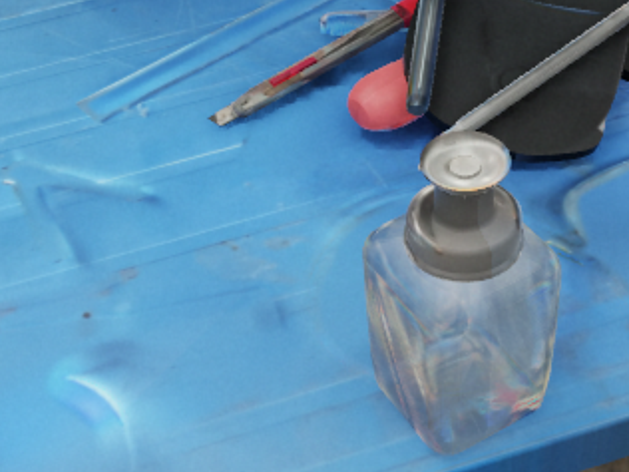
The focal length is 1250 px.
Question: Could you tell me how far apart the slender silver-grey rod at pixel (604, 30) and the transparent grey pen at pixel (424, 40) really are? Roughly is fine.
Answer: 9 cm

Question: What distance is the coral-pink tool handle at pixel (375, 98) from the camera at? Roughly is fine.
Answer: 58 cm

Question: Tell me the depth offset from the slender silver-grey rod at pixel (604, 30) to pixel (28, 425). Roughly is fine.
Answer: -10 cm

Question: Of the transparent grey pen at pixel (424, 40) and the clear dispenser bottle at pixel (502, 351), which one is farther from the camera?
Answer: the transparent grey pen

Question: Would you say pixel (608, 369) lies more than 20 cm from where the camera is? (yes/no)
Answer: yes

